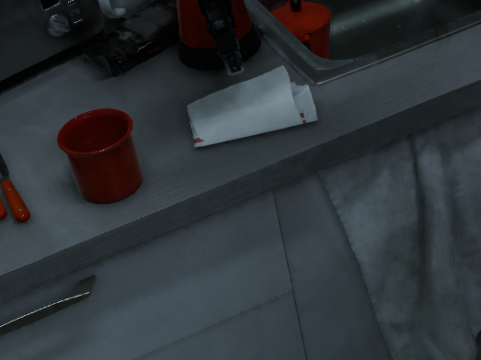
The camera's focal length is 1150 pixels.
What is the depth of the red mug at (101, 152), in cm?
140.7
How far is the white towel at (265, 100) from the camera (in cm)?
146.8
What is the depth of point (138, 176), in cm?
138.2
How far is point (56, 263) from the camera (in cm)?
133.1
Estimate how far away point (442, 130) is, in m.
1.500
